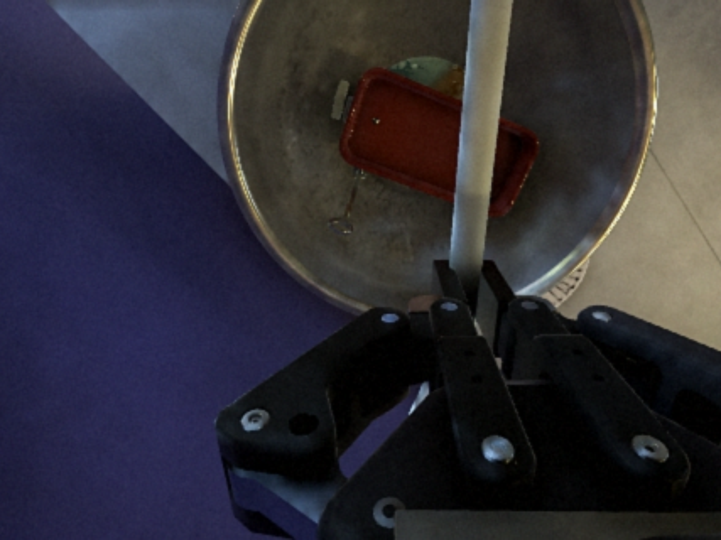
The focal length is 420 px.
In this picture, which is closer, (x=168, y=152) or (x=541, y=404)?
(x=541, y=404)

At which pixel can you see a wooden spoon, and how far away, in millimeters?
[482, 157], 133 millimeters

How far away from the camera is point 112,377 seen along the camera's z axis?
0.578ft

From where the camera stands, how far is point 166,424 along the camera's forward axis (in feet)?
0.590

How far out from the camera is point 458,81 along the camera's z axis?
0.246m

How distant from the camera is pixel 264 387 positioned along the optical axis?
90mm

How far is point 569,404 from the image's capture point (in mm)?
82

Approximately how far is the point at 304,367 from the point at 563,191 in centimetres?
19.5

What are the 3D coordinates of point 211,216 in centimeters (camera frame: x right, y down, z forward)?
(-10.7, -3.9, 31.0)

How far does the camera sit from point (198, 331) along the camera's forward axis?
0.227 meters

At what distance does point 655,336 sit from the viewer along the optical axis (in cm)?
10.2

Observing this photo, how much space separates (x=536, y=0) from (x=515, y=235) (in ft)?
0.395

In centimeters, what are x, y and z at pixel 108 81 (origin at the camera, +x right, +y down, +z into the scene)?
(-18.6, -14.0, 32.4)

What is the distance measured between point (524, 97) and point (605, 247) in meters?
0.121

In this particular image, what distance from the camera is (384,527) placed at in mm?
63

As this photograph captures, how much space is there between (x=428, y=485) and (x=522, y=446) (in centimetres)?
1.7

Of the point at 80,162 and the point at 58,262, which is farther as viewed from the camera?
the point at 80,162
